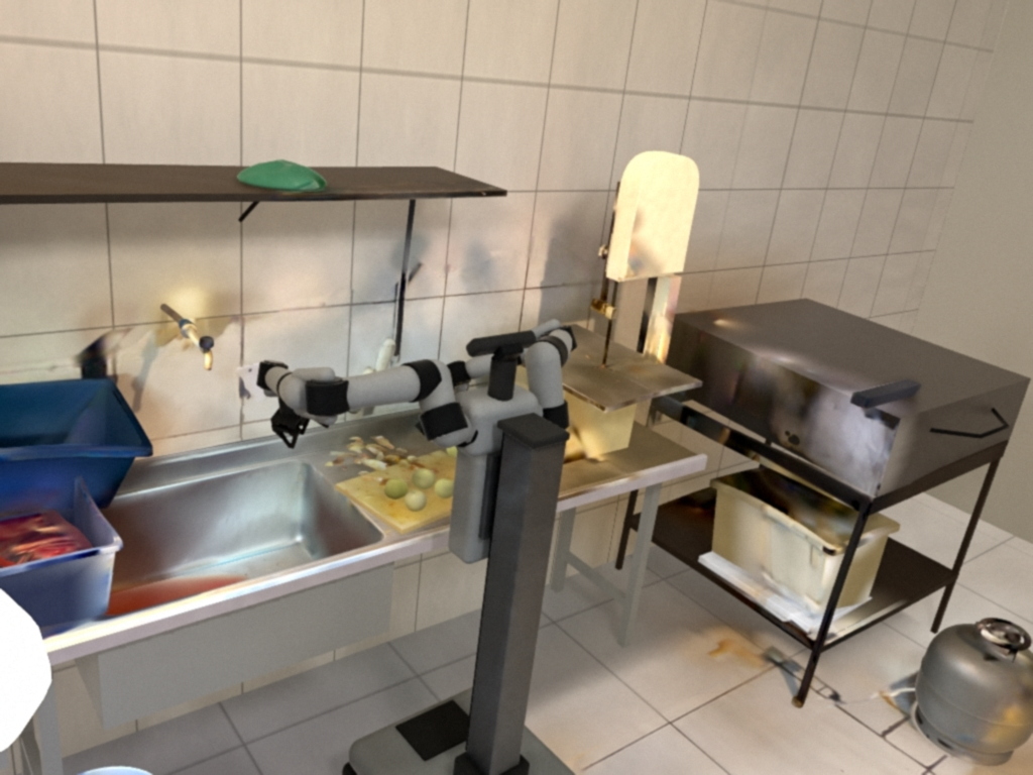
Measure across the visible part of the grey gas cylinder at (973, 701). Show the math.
Physical span ≈ 44.5 cm
Opposite edges: (973, 623), (973, 763)
Span in pixels = 763 − 623 = 140 px
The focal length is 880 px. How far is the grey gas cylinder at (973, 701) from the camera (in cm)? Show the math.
Depth = focal length × physical span ÷ span in pixels = 880 × 44.5 ÷ 140 = 279.7 cm
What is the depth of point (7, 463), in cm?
184.7
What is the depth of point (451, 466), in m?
2.541
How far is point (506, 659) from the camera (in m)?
2.069
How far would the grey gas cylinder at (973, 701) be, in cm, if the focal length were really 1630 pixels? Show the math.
Depth = focal length × physical span ÷ span in pixels = 1630 × 44.5 ÷ 140 = 518.1 cm
